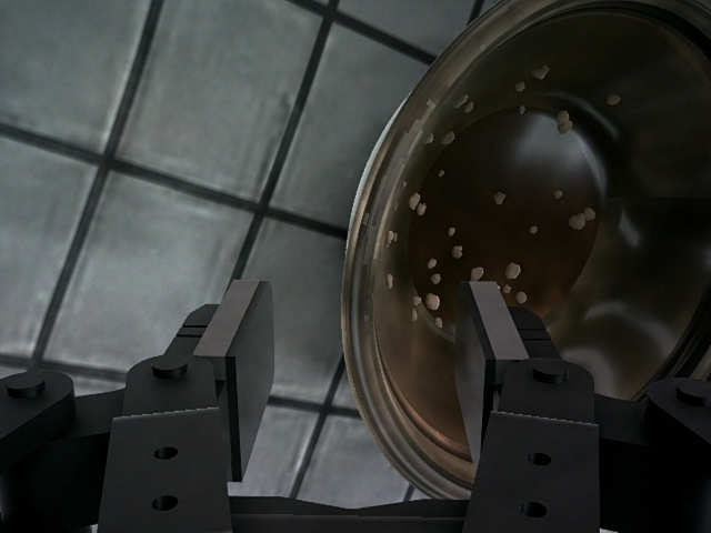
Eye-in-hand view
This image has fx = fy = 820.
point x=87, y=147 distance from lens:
6.7 inches.
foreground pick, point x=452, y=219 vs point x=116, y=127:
Point x=116, y=127.
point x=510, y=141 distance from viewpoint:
8.4 inches.
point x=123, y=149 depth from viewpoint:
6.8 inches.
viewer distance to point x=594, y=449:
3.4 inches.
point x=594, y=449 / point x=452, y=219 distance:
5.1 inches.
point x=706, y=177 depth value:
8.7 inches.
